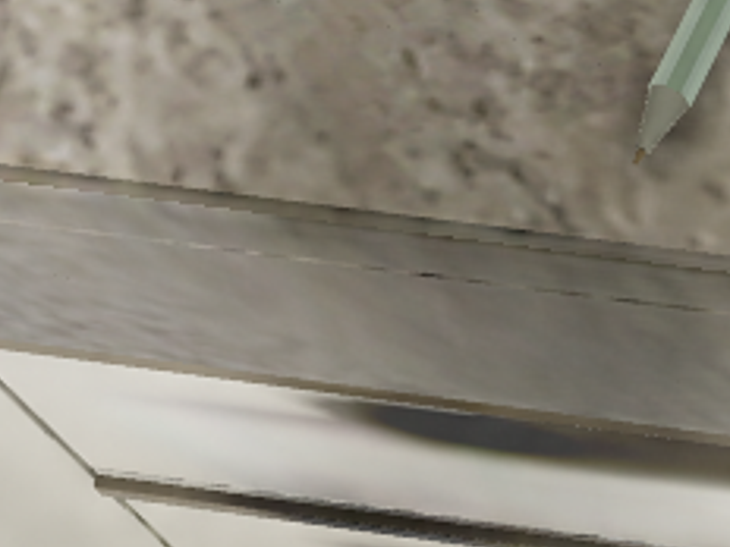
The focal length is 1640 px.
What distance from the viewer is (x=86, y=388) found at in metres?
0.462

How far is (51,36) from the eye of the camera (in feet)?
1.073

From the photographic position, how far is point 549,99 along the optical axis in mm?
308

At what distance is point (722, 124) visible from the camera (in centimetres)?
30.1

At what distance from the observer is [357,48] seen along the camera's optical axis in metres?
0.317

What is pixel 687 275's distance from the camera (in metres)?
0.294

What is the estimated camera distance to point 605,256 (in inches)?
11.62

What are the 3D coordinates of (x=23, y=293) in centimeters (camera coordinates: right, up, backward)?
(-7.4, -0.5, -37.4)

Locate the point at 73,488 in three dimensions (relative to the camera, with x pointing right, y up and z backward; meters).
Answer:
(-0.099, -0.074, -0.579)

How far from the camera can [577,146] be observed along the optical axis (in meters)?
0.303

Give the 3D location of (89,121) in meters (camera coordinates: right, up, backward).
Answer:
(-0.051, 0.028, -0.318)

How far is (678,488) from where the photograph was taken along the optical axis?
0.448m

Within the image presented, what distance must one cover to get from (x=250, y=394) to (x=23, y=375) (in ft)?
0.216

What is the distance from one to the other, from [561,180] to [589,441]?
0.139 m
